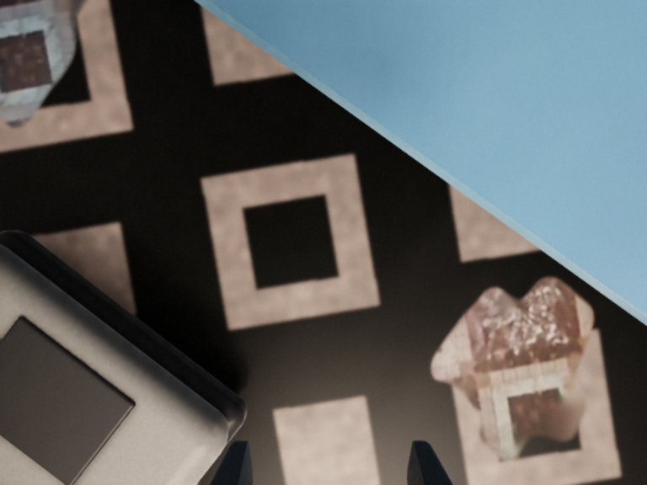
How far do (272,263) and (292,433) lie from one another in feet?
0.992

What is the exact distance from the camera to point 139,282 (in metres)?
0.898

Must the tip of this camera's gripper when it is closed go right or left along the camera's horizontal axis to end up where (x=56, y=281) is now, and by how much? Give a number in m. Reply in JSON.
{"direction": "left", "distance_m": 0.413}

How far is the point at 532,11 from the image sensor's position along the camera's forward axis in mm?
211

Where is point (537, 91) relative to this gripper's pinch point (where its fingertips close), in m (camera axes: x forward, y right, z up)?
(0.101, 0.087, 0.108)

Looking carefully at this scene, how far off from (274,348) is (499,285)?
40.8 centimetres

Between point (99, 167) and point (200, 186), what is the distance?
0.584ft

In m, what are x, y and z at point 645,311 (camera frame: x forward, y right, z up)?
(0.216, 0.135, -0.029)

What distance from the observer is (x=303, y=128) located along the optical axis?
88.8 cm

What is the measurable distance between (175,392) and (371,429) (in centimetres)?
36.2

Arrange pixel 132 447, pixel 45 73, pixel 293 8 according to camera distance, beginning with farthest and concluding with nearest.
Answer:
1. pixel 45 73
2. pixel 132 447
3. pixel 293 8

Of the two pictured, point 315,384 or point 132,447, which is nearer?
point 132,447

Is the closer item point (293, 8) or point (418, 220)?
point (293, 8)

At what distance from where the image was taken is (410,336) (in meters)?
0.901

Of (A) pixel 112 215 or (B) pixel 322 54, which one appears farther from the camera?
(A) pixel 112 215

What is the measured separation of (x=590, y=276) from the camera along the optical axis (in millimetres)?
216

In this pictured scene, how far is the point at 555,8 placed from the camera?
21.1 centimetres

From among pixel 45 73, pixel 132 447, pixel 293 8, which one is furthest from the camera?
pixel 45 73

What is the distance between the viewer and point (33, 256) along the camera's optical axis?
796 mm

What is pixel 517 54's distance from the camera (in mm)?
212

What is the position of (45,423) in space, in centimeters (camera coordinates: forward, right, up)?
(70.4, -38.0, -24.8)

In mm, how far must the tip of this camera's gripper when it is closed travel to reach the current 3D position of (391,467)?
880

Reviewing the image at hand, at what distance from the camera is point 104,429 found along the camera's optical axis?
0.704m

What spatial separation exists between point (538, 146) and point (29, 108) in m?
0.920

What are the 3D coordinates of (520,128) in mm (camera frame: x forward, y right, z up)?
(213, 81, 47)

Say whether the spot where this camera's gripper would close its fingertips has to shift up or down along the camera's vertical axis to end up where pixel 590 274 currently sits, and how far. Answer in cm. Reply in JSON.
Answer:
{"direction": "up", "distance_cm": 3.2}

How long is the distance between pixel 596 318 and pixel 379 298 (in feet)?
1.251
